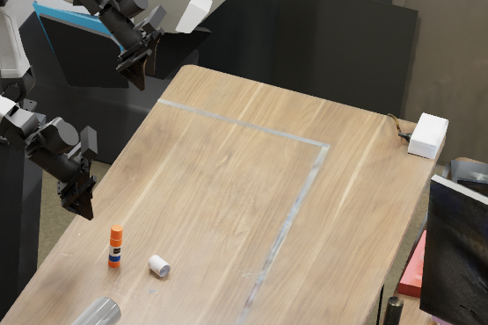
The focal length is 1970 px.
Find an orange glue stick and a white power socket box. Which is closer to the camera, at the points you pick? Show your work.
Orange glue stick: pixel (114, 247), depth ≈ 446.7 cm
White power socket box: pixel (432, 132), depth ≈ 506.0 cm
Compare the depths: 446.7 < 506.0
Closer: orange glue stick
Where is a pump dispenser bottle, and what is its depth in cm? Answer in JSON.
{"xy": [91, 324], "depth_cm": 421.7}
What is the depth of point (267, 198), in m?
4.80
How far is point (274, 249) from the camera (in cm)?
463.4
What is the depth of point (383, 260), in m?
4.65
